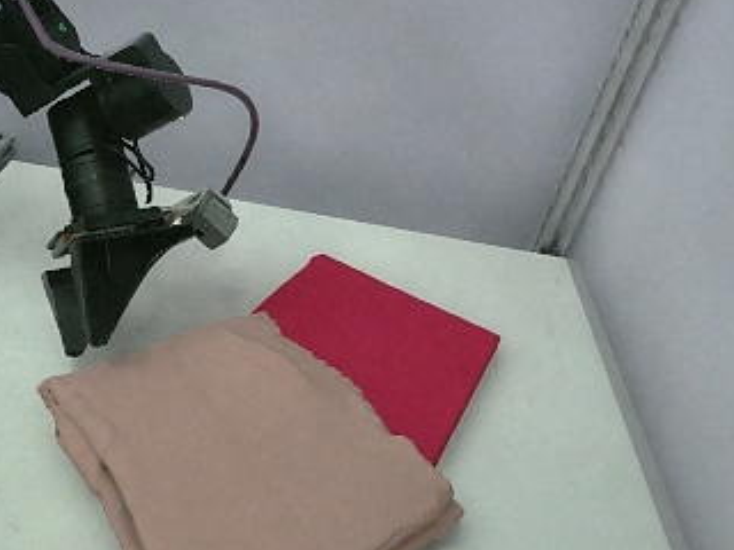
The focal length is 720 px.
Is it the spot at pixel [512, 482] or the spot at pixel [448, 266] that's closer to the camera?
the spot at pixel [512, 482]
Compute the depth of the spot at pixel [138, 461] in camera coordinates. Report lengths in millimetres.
roughly 480 mm
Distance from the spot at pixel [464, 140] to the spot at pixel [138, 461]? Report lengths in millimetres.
roughly 620 mm
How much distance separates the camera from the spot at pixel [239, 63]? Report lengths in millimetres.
roughly 893 mm
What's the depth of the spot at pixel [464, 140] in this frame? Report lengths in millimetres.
roughly 954 mm
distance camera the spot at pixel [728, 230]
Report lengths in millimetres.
roughly 675 mm
